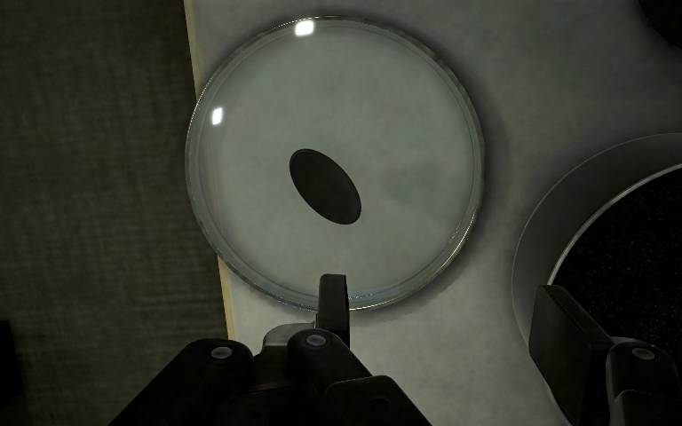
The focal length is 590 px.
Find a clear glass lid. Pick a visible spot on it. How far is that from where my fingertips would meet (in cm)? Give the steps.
Where the fingertips would meet: at (436, 304), depth ~ 17.1 cm
Clear glass lid: at (392, 176), depth ~ 43.6 cm
Forward = object depth - fingertip depth = 43.6 - 17.1 = 26.5 cm
Right of the fingertips ~ 1.0 cm
Down from the fingertips ~ -5.4 cm
Distance = sqrt(forward**2 + right**2 + down**2) = sqrt(26.5**2 + 1.0**2 + (-5.4)**2) = 27.1 cm
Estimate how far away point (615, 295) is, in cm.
47.7
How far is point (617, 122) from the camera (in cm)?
44.5
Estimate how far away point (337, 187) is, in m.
0.410
